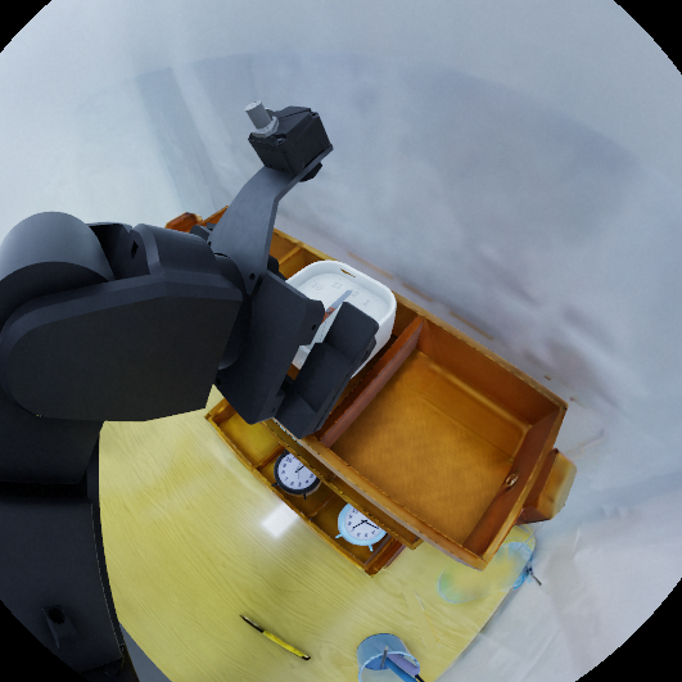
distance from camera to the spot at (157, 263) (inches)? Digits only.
3.2
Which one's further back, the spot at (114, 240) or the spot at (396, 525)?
spot at (396, 525)
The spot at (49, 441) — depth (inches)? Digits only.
2.5
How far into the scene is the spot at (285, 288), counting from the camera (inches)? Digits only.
4.5
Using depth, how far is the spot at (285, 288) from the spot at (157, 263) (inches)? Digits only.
2.0
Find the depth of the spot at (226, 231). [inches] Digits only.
5.0
